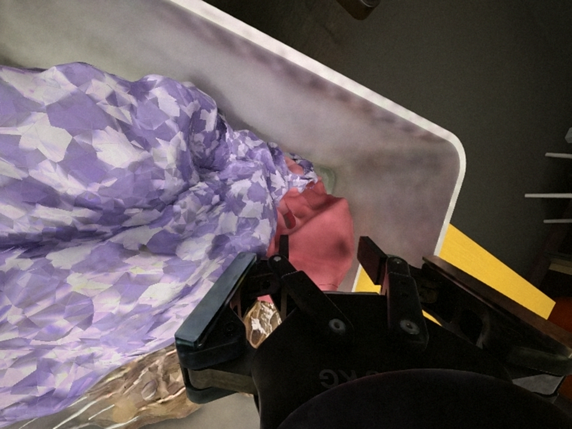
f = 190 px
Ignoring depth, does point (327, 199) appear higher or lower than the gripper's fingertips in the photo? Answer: higher
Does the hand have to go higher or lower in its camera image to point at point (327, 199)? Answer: up
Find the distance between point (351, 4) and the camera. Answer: 0.19 m
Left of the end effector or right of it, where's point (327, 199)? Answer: right
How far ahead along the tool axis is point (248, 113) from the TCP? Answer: 0.03 m
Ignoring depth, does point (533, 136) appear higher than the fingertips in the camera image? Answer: yes
